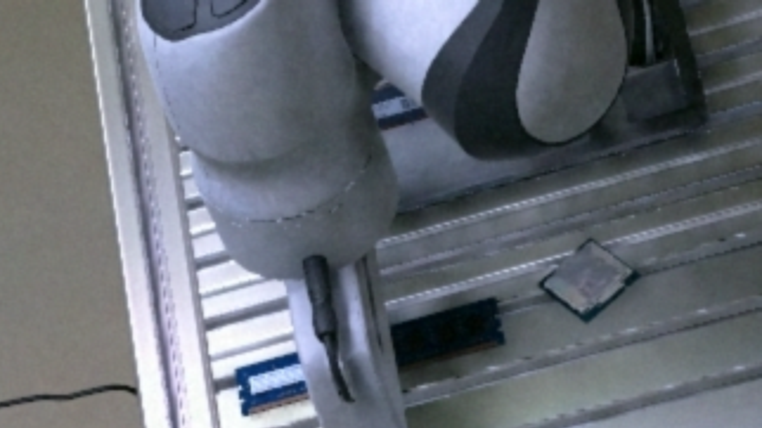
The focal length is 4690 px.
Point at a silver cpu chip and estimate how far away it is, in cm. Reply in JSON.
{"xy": [573, 287], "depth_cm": 227.4}
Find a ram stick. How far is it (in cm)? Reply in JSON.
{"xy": [476, 334], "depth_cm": 227.7}
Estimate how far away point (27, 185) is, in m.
3.53
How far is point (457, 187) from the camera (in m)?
2.33
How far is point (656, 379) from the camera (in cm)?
223.3
